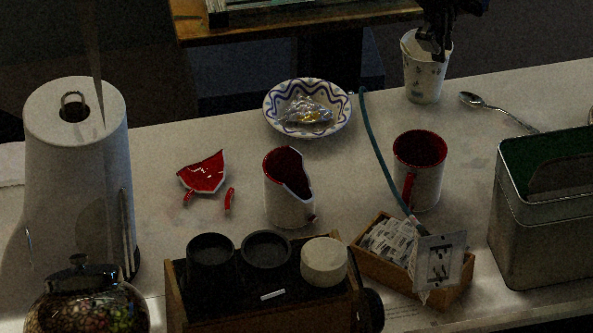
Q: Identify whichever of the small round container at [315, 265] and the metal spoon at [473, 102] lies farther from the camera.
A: the metal spoon
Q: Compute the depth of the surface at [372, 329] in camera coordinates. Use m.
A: approximately 2.5 m
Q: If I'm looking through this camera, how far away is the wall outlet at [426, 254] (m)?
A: approximately 2.4 m
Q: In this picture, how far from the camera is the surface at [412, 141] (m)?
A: approximately 2.9 m
